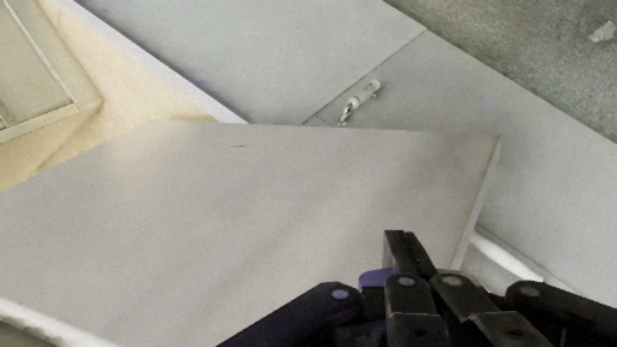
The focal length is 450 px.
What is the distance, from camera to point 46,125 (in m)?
0.554

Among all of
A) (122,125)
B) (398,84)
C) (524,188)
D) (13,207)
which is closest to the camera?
(13,207)

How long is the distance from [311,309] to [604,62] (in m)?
1.234

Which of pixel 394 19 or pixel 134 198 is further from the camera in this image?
pixel 394 19

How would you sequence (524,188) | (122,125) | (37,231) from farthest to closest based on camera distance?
1. (524,188)
2. (122,125)
3. (37,231)

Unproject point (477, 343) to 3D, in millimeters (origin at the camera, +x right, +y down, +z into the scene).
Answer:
(36, 36, 96)

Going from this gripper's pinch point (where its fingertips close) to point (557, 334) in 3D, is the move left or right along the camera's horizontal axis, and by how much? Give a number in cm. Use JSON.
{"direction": "right", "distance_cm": 3.3}

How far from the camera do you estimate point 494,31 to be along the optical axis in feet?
3.812

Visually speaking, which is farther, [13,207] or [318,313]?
[13,207]

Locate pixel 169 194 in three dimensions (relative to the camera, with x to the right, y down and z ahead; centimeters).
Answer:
(-10.3, 1.6, 33.4)

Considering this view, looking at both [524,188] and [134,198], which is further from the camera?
[524,188]

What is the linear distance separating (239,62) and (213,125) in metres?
0.253

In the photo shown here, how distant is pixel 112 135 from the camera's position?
2.124 ft

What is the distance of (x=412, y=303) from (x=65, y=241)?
0.259 meters

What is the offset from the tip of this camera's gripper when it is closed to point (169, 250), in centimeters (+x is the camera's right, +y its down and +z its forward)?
(-11.4, 1.4, 9.8)

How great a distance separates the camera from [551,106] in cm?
106.6

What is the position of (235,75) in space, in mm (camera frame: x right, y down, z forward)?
(-106, -143, 659)

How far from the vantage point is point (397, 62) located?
3.003 feet

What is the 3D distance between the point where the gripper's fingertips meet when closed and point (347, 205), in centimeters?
11.4

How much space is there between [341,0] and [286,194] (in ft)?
2.790

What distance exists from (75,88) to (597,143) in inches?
40.51

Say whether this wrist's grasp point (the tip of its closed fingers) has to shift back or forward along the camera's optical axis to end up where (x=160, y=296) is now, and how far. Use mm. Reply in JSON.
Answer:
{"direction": "forward", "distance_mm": 60}

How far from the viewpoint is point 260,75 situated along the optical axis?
2.247 ft

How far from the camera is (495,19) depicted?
3.767ft

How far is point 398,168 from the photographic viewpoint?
0.317 meters

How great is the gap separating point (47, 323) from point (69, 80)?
1.490 feet

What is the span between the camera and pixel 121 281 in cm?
24.5
